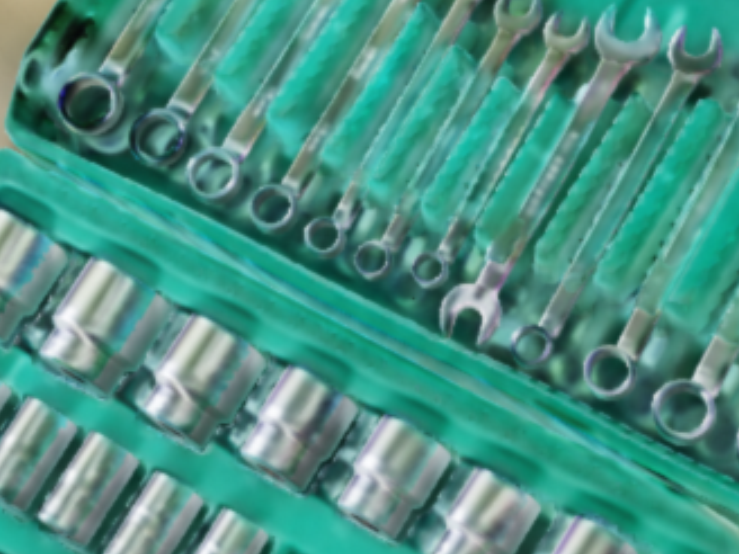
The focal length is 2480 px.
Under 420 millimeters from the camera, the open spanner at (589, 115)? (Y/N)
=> N
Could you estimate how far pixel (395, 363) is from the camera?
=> Its depth is about 952 millimeters.
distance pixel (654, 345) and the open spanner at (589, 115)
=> Around 96 millimeters, point to point.
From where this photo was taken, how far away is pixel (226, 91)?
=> I'd say 1038 millimeters.
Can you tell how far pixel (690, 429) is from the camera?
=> It's roughly 954 millimeters from the lens.
